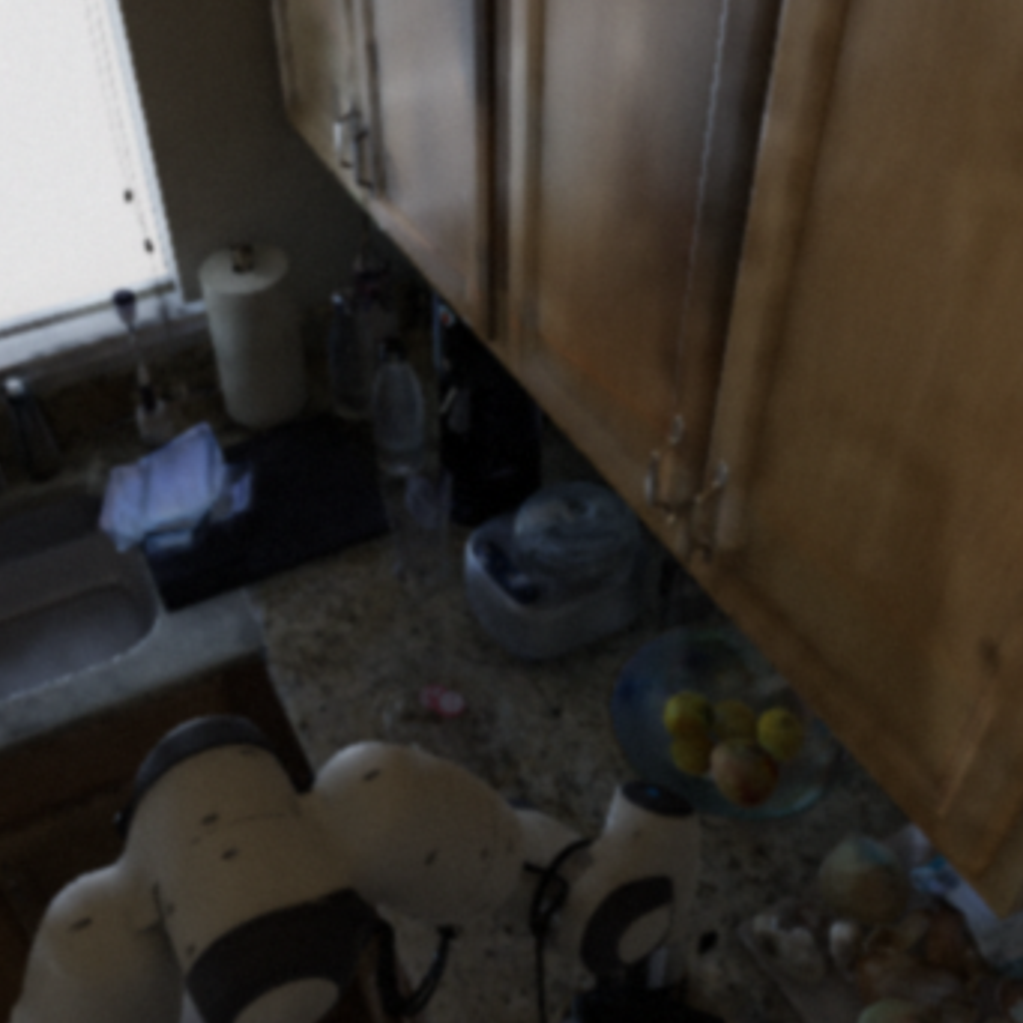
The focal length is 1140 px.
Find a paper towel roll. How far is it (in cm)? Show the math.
Location: (234, 285)
Edges: (212, 343), (299, 331)
Size in the image = √((299 − 212)² + (343 − 331)²) = 88 px
Actual size ≈ 15.0 cm
Distance = focal length × actual size ÷ size in the image = 1140 × 15.0 ÷ 88 = 194.3 cm
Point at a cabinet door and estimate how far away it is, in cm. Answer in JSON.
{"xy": [411, 103], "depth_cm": 137.0}
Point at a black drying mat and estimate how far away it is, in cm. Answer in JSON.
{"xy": [327, 483], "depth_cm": 192.2}
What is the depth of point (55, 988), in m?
0.723
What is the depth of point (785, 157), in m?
0.770
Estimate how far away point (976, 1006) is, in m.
1.243
